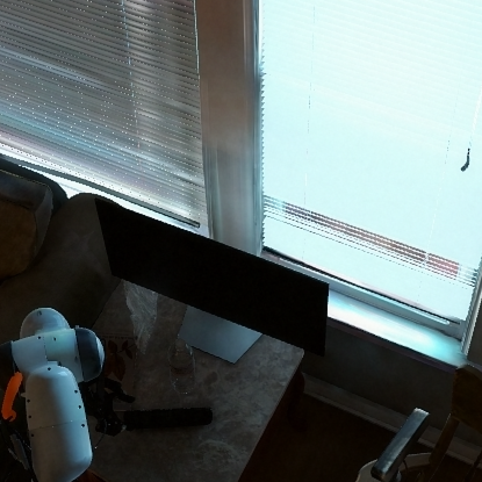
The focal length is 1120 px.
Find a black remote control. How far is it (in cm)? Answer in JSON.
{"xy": [198, 415], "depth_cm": 280.6}
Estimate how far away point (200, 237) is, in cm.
263.7
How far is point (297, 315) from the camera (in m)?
2.713
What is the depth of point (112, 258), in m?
2.929
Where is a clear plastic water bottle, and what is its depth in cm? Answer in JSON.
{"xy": [180, 365], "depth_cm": 276.6}
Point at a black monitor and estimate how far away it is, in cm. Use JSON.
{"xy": [247, 285], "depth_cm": 271.0}
